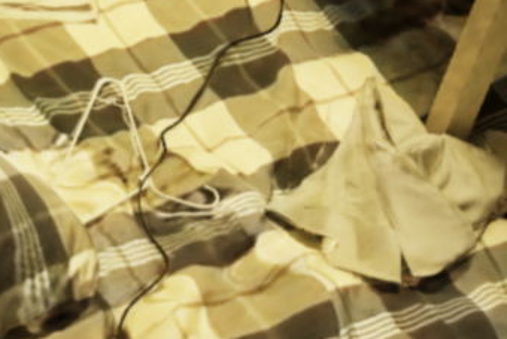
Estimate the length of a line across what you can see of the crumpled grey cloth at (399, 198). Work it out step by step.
Actual size ~ 25.8 cm
Edges: (336, 149), (468, 253)
Size in the image = sqrt((468 - 336)**2 + (253 - 149)**2) = 168 px
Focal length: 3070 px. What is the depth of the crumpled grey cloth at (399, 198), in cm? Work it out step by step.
Distance from the camera = focal length * actual size / size in the image = 3070 * 25.8 / 168 = 471.5 cm
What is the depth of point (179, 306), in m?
4.458
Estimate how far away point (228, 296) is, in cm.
453.7
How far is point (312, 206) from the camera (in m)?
4.659
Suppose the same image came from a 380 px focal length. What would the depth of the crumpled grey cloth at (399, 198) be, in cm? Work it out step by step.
Distance from the camera = focal length * actual size / size in the image = 380 * 25.8 / 168 = 58.4 cm
